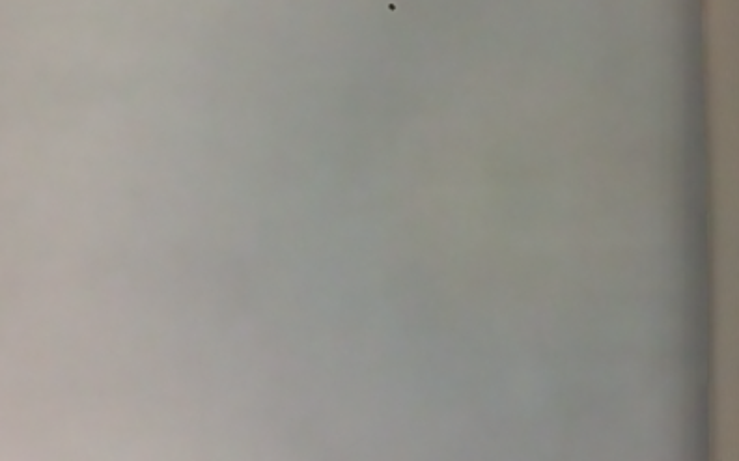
real distance pixel x=697, y=368 to pixel x=376, y=101 = 9.3cm
real distance pixel x=437, y=198 to pixel x=221, y=336 = 5.5cm
real distance pixel x=111, y=262 to pixel x=79, y=94 = 4.0cm
pixel x=437, y=198 depth (from camera) = 22.8cm
